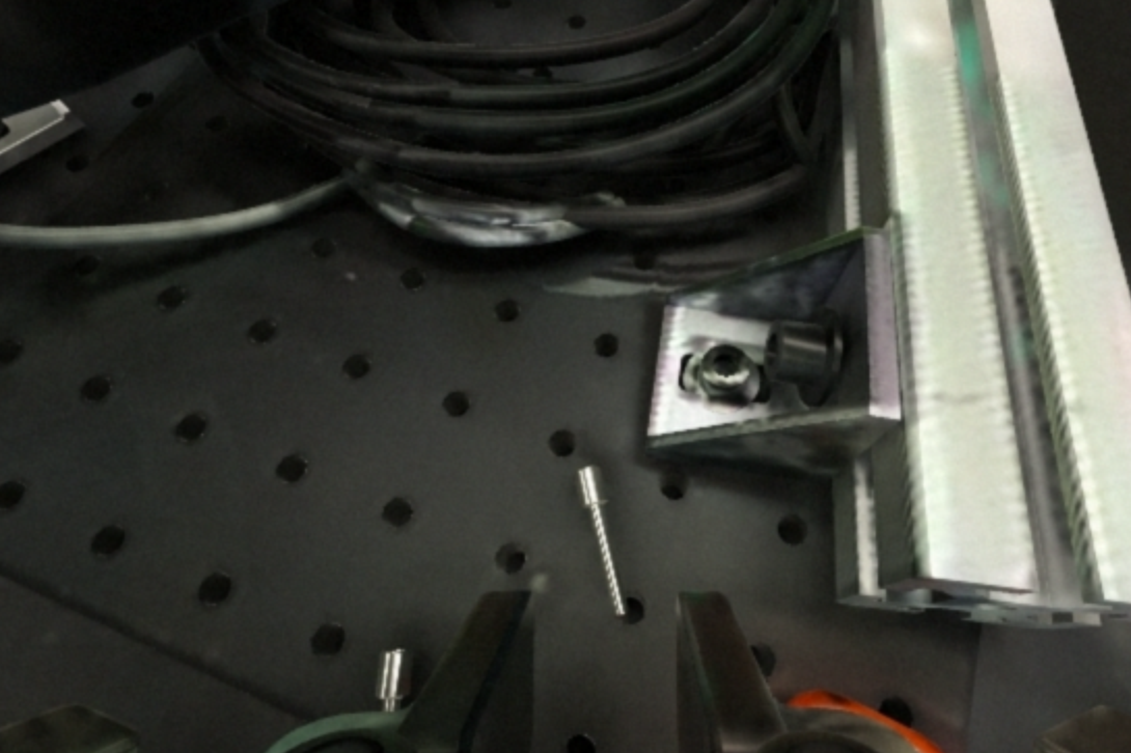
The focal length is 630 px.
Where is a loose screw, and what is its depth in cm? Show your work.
Pixel: (594, 500)
Endpoints: (585, 466), (622, 615)
Size in the image = √((622 - 585)² + (615 - 466)²) = 154 px
Physical size ≈ 2.9 cm
Distance = focal length · physical size / size in the image = 630 · 2.9 / 154 = 11.9 cm
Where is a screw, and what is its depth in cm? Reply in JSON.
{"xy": [391, 675], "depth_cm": 10.9}
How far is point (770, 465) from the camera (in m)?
0.12
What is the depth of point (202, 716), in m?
0.12
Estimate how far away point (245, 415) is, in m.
0.14
